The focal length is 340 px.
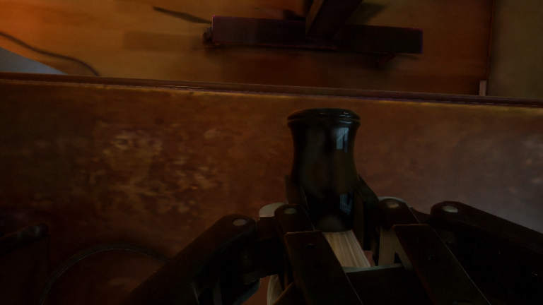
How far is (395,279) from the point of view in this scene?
8.8cm

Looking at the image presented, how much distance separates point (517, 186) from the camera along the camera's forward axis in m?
0.255

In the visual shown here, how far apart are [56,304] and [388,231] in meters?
0.242

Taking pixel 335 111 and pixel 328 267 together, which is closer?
pixel 328 267

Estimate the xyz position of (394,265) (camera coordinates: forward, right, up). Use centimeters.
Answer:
(9.5, 3.5, -3.2)

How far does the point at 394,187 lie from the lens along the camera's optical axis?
0.818 ft

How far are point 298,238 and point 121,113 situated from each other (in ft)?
0.610

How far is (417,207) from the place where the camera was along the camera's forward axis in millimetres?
251

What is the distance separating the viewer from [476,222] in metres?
0.109

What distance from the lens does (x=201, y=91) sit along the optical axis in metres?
0.239

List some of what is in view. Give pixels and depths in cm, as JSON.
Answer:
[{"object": "dark cable", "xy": [43, 294], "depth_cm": 20.7}]

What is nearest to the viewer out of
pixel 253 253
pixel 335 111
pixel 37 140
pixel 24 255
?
pixel 253 253

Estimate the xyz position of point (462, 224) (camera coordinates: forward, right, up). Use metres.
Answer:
(0.111, 0.063, -0.024)

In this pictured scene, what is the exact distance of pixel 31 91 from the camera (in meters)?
0.233

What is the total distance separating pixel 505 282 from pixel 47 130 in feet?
0.872

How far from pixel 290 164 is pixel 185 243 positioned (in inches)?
3.67

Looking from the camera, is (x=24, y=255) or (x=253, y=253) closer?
(x=253, y=253)

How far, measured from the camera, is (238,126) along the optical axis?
24.1cm
